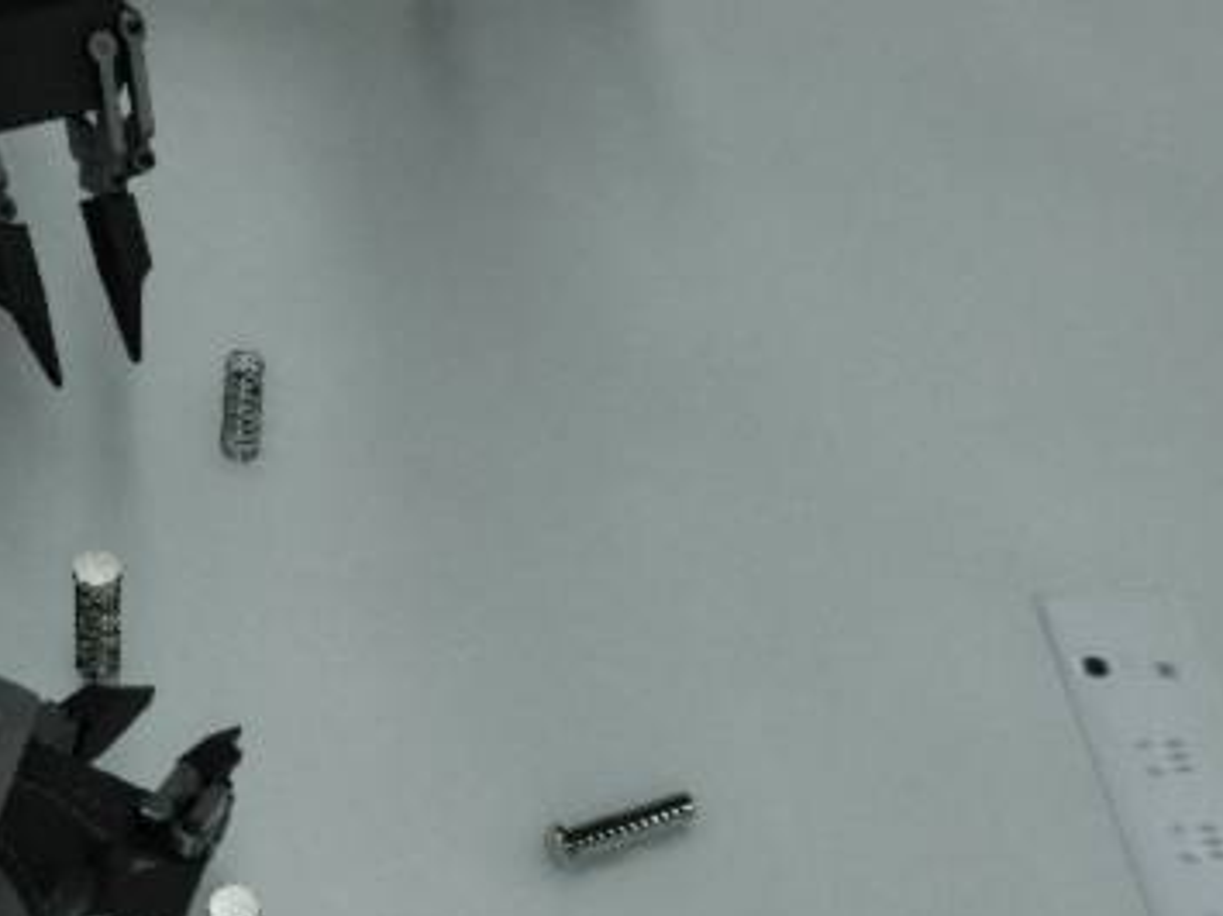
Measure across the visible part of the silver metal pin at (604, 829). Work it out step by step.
Actual span: about 5.9 cm
Edges: (547, 851), (688, 797)
Span in the image = sqrt((688 - 547)^2 + (851 - 797)^2) = 151 px
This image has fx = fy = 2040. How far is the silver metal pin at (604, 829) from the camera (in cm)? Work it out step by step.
Distance from the camera = focal length * actual span / span in the image = 2040 * 5.9 / 151 = 79.7 cm
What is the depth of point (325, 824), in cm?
74.7
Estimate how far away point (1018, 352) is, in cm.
98.9
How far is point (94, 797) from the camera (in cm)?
58.7
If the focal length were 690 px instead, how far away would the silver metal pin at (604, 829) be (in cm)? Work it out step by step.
Distance from the camera = focal length * actual span / span in the image = 690 * 5.9 / 151 = 27.0 cm
